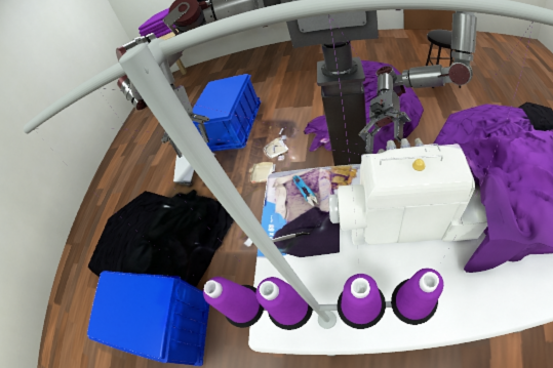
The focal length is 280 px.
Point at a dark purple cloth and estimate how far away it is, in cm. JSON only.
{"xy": [326, 241], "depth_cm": 70.5}
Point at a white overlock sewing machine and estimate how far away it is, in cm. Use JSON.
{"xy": [391, 205], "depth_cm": 52.3}
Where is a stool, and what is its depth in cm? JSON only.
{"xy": [444, 35], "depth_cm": 174.9}
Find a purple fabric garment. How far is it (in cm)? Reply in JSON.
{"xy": [528, 212], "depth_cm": 52.5}
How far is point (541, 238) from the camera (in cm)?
47.8
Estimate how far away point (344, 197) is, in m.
0.583
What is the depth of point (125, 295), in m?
1.177
